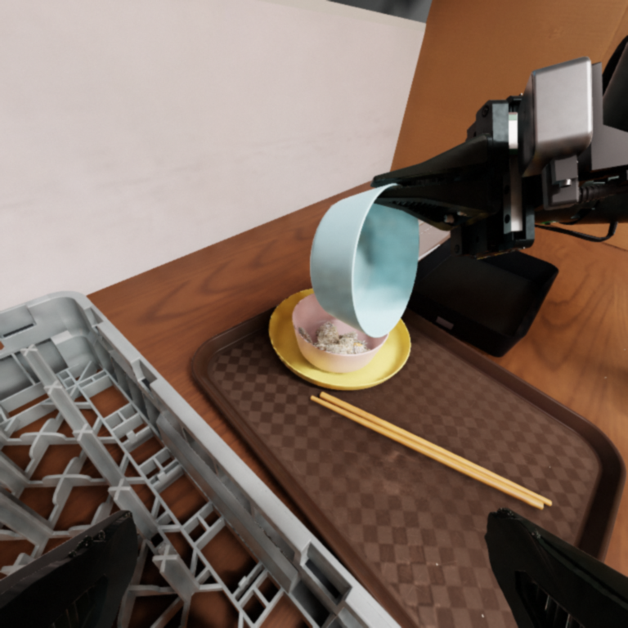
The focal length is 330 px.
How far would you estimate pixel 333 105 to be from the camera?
697 millimetres

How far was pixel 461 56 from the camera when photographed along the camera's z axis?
0.81m

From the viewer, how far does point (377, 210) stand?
0.29 metres

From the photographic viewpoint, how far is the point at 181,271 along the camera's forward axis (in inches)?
21.24

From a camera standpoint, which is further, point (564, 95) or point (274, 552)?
point (274, 552)

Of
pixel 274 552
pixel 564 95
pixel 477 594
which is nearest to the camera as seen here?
pixel 564 95

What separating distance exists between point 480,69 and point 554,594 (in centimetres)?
104.3

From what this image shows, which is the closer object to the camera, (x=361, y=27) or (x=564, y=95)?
(x=564, y=95)

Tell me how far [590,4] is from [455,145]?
33.3 centimetres

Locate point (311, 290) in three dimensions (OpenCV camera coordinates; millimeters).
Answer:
(-4, -35, 489)

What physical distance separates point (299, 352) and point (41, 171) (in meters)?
0.36

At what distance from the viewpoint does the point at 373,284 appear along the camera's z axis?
0.32m

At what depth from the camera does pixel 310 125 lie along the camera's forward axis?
0.67m

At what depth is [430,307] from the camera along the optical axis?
1.562ft

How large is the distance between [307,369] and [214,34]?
46.9 cm

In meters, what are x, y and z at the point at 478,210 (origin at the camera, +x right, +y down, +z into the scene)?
(0.111, -0.070, 0.220)

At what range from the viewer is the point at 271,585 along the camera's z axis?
0.806 feet
